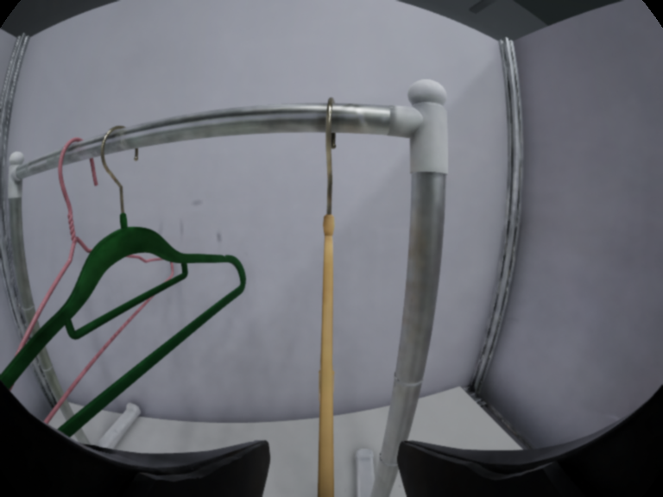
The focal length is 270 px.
Gripper needs to face the pink hanger at (46, 299). What's the shift across and up/down? Round it. Spell it out. -> Twenty-four centimetres to the left; two centimetres up.
Gripper needs to face the green hanger at (91, 271). What's the shift across and up/down? Round it. Spell it out. -> Eighteen centimetres to the left; four centimetres up.
Gripper needs to face the clothes rack at (381, 121). What's the shift across and up/down? Round it. Spell it out. -> Three centimetres to the right; thirteen centimetres up.
Gripper needs to face the yellow hanger at (326, 326). What's the shift across and up/down? Round it. Spell it out. -> Zero centimetres to the left; three centimetres up.
